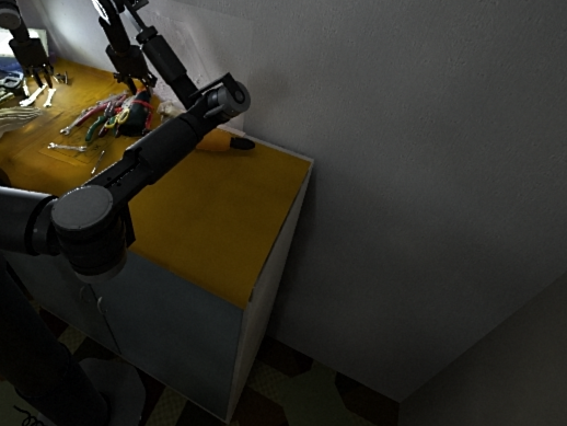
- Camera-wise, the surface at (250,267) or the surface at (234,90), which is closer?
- The surface at (234,90)
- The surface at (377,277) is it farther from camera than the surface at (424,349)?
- No
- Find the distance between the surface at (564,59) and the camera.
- 0.756 m
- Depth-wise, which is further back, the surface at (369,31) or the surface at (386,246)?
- The surface at (386,246)
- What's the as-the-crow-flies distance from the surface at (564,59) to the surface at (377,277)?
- 0.995 m
